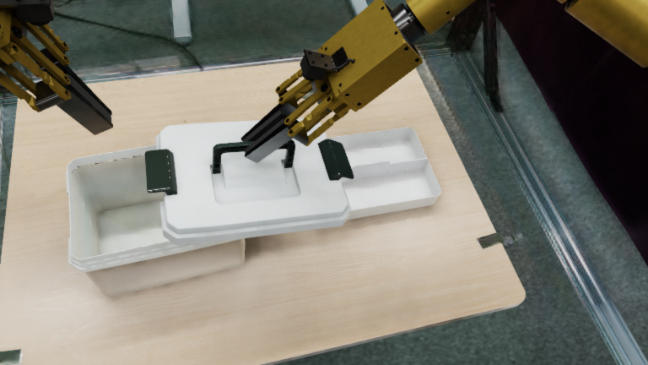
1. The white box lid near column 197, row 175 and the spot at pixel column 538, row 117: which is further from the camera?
the spot at pixel column 538, row 117
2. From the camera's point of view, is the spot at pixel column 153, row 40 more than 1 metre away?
yes
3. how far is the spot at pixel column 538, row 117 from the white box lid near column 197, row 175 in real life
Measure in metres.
1.67 metres
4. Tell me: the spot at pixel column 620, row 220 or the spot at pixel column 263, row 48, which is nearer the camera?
the spot at pixel column 620, row 220
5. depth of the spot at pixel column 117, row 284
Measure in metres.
0.71 metres
